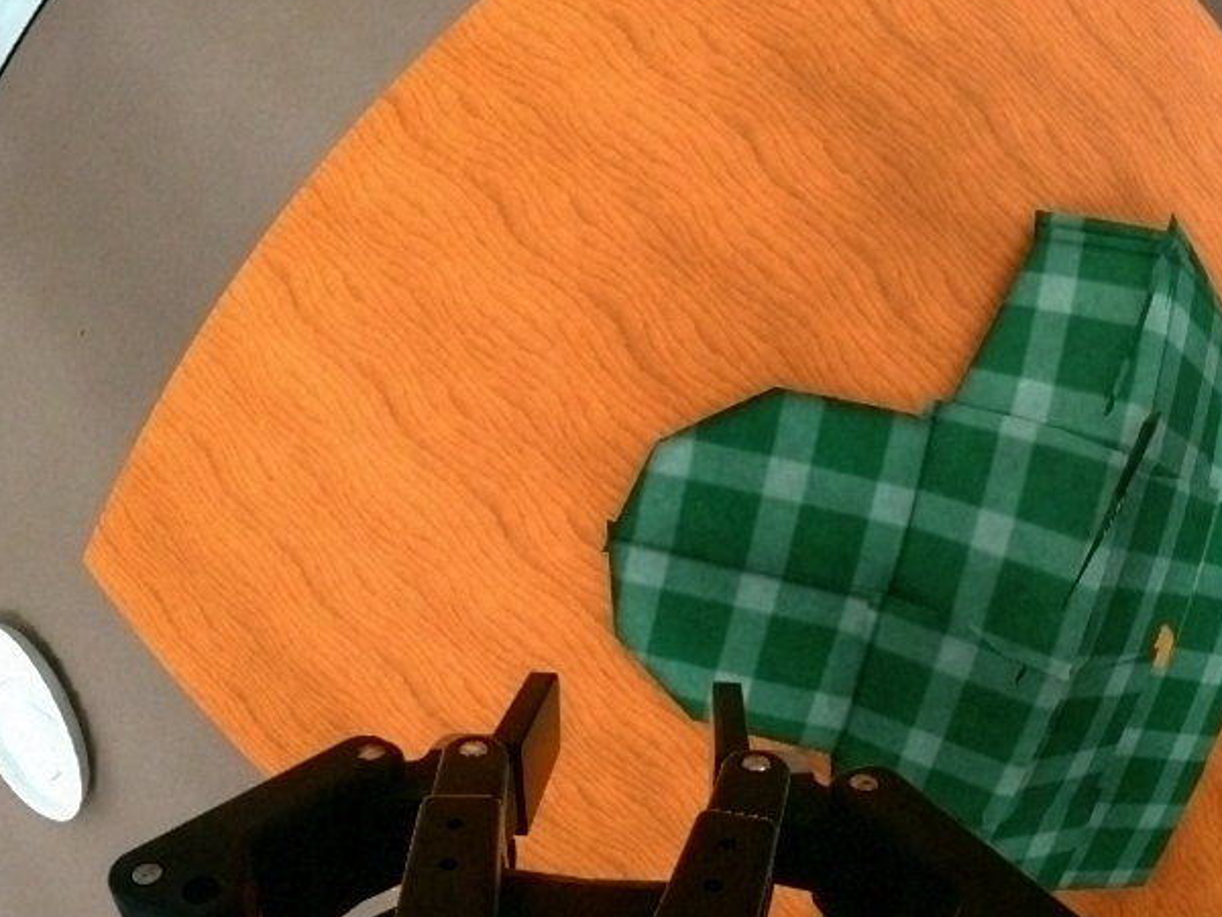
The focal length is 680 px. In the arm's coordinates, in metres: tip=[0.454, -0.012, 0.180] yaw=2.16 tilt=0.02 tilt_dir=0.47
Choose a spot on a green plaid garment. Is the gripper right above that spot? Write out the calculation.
Green plaid garment: pixel (829, 541)
Spot straight below the gripper: (656, 604)
Gap right in the image ≈ 0.061 m
Gap up in the image ≈ 0.027 m
Image right, in the arm's axes = (cos(yaw), sin(yaw)) = (cos(2.16), sin(2.16)) = (-0.556, 0.831)
Image up, in the arm's axes = (-sin(yaw), cos(yaw)) = (-0.831, -0.556)
Move = gap right · image right + gap up · image up = 0.061 · (-0.556, 0.831) + 0.027 · (-0.831, -0.556) = (-0.056, 0.036) m
Target = tip + move = (0.454, -0.012) + (-0.056, 0.036) = (0.398, 0.024) m
Distance to move = √((-0.056)² + 0.036²) = 0.067 m
Lined up (within 0.02 m)? 0.067 ≥ 0.02, so no
